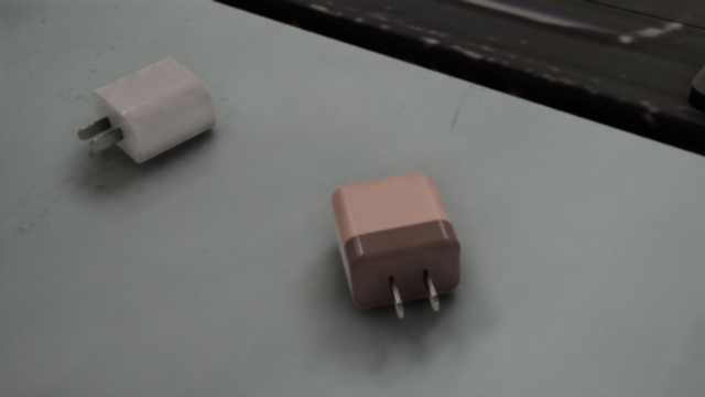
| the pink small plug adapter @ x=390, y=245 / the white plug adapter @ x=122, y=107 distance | 15.5 cm. |
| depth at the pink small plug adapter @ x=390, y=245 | 29.4 cm. |
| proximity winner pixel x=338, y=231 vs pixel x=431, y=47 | Pixel x=338, y=231. |
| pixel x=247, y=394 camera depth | 28.3 cm. |
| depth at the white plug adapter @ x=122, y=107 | 37.6 cm. |
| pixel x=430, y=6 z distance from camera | 47.9 cm. |
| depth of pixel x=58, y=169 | 39.1 cm. |
